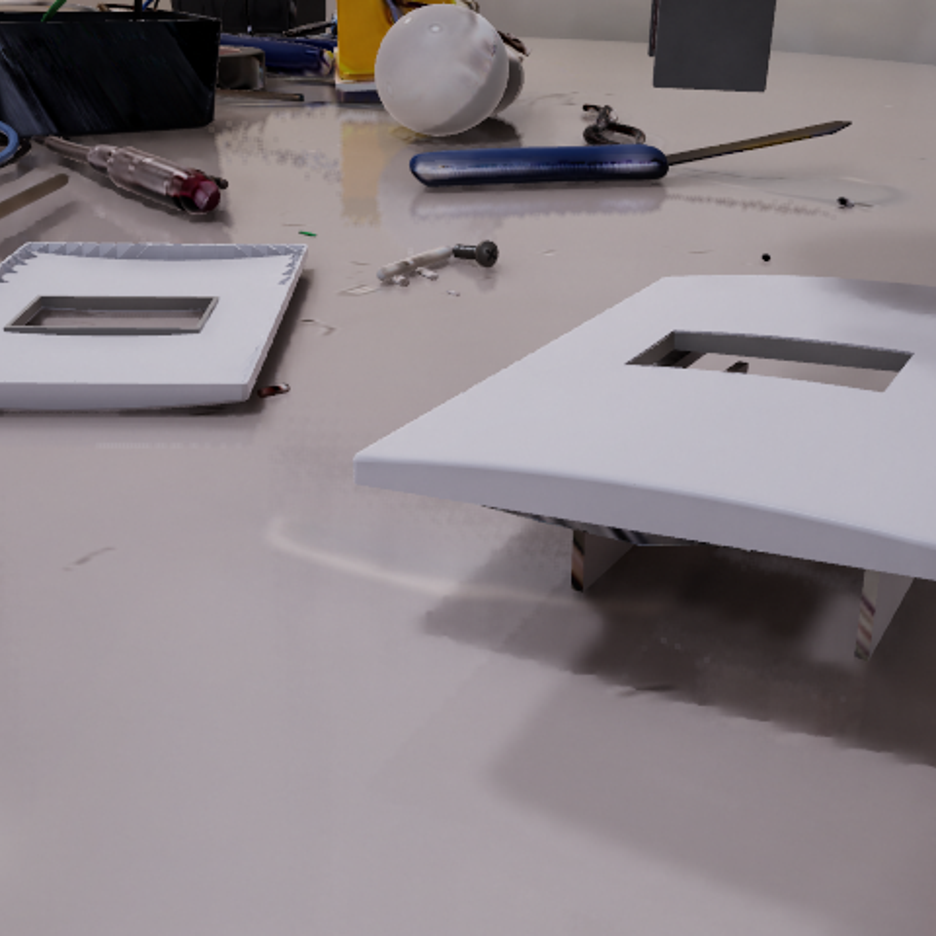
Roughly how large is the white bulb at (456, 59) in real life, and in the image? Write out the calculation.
Actual span ≈ 5.8 cm
Opposite edges: (396, 120), (491, 25)
Span in pixels = √((491 − 396)² + (120 − 25)²) = 134 px
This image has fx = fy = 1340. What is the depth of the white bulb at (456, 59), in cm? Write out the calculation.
Distance from the camera = focal length × actual span / span in pixels = 1340 × 5.8 / 134 = 58.0 cm
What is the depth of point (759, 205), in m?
0.47
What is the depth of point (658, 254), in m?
0.40
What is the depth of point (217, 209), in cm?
45.8
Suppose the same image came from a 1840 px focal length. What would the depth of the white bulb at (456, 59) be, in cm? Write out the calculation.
Distance from the camera = focal length × actual span / span in pixels = 1840 × 5.8 / 134 = 79.6 cm
